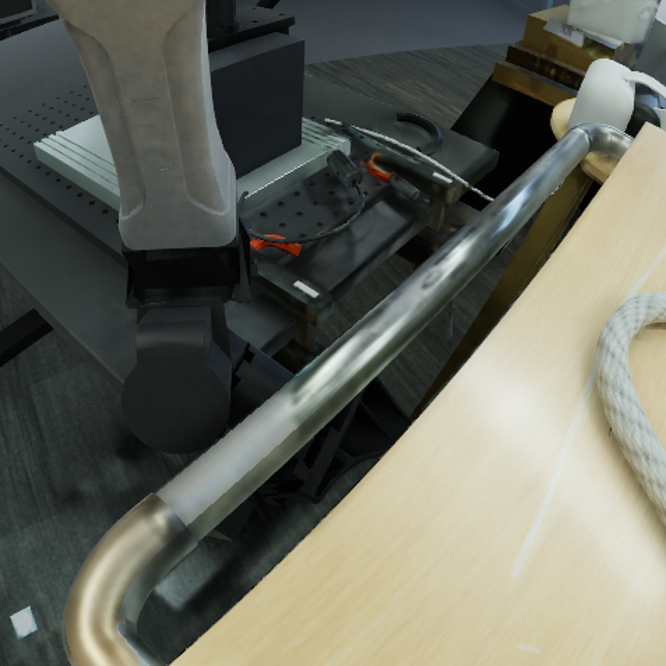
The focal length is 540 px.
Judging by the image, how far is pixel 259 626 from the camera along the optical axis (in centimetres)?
16.9

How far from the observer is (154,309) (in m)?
0.294

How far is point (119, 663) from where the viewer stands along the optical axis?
163mm

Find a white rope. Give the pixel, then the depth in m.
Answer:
(615, 379), 0.238 m

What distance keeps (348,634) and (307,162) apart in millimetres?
480

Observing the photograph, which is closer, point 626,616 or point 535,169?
point 626,616

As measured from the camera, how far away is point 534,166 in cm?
43.1

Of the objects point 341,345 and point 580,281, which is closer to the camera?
point 341,345

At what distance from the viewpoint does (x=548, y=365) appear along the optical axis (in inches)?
10.31

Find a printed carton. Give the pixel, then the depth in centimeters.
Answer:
[567, 73], 110.3 centimeters

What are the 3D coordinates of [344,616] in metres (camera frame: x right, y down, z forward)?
(0.006, 0.100, 0.175)

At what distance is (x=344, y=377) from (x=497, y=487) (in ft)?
0.305

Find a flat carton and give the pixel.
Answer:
(521, 81)

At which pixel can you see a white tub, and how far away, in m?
(627, 7), 1.031 m

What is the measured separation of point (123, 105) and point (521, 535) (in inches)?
9.32

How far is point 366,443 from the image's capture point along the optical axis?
38.1 centimetres

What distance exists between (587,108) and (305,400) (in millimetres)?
547

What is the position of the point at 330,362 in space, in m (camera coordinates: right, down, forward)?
(-0.001, 0.015, 0.269)

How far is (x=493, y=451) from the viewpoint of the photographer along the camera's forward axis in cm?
22.6

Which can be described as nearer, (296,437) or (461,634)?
(461,634)

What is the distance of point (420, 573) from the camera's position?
18.8 centimetres
